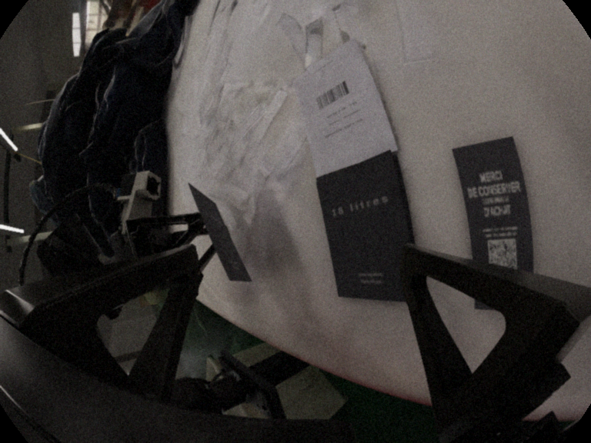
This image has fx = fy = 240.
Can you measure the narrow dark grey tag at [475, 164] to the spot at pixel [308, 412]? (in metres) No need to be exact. 1.42 m
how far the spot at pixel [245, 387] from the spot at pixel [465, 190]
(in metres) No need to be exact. 0.44 m
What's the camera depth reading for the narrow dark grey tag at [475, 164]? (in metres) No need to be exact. 0.10 m
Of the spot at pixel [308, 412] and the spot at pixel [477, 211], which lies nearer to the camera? the spot at pixel [477, 211]
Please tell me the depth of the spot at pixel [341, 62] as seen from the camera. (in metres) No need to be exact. 0.15 m
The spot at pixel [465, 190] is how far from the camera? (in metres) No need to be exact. 0.11 m
